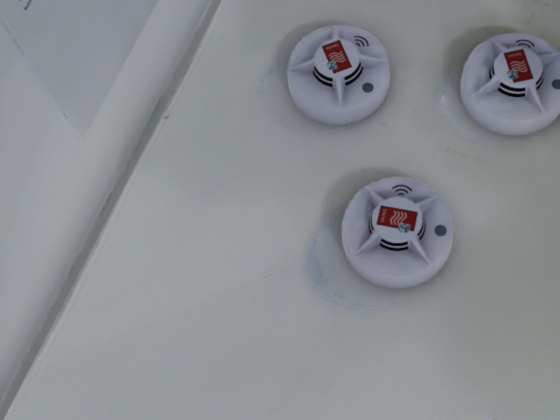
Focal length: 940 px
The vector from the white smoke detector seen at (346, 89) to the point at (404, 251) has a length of 17 cm.
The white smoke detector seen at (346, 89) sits 87 cm from the camera.
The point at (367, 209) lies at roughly 82 cm from the camera.
